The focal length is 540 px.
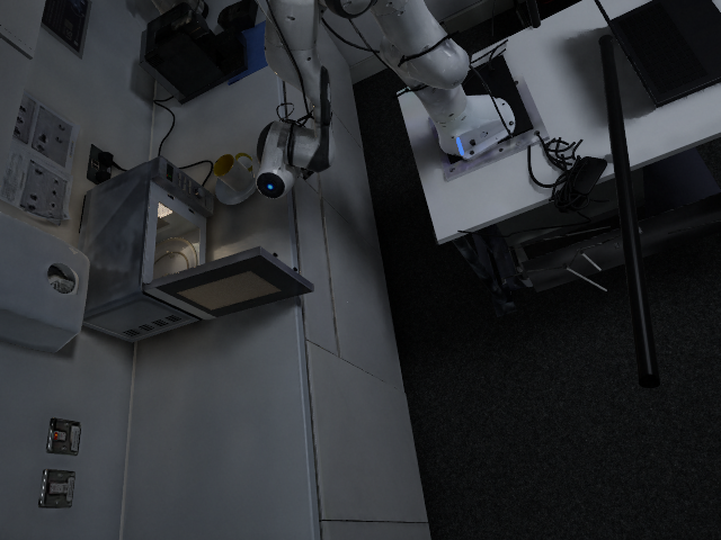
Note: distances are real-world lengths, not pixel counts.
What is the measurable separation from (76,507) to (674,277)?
1.98 meters

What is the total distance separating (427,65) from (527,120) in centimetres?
41.5

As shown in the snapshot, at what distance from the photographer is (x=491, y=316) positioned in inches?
84.92

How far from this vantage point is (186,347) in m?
1.59

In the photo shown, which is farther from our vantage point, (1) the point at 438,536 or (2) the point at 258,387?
(1) the point at 438,536

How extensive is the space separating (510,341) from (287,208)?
102.5 cm

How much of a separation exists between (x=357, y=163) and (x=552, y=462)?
4.777 feet

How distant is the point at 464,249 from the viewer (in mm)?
1670

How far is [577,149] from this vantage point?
4.727ft

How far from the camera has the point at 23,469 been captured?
1.25m

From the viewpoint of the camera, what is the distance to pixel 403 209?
8.371 feet

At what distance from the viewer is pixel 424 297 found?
232.4 centimetres

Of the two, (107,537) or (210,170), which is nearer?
(107,537)

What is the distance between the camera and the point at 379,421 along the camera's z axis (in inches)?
68.10

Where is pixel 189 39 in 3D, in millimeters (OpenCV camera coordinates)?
(-581, -784, 1850)

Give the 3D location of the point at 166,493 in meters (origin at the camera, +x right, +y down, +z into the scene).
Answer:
(-0.506, 0.582, 1.415)

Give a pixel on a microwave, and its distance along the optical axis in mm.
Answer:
(122, 291), 1410 mm

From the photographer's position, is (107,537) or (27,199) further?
(27,199)

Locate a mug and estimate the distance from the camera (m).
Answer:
[224, 164], 1.724 m

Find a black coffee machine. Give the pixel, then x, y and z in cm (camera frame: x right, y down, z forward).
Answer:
(168, 46), at (-65.7, -76.5, 186.1)
